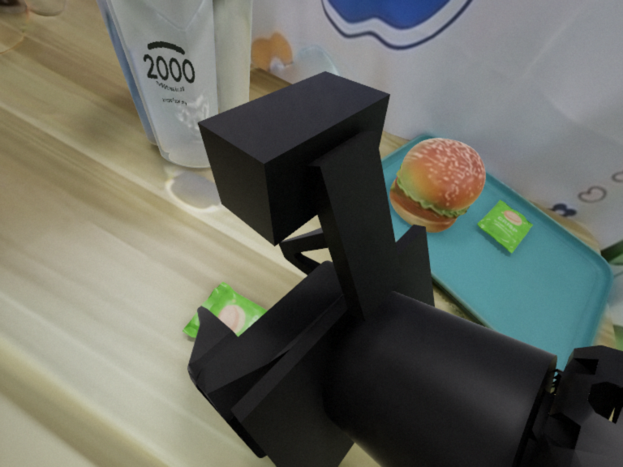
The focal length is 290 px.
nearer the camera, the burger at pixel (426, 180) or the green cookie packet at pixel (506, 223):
the burger
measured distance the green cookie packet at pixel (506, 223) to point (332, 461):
35.4 centimetres
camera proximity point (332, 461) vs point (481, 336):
point (481, 336)
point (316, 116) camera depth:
6.6 centimetres
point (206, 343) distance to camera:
11.3 centimetres
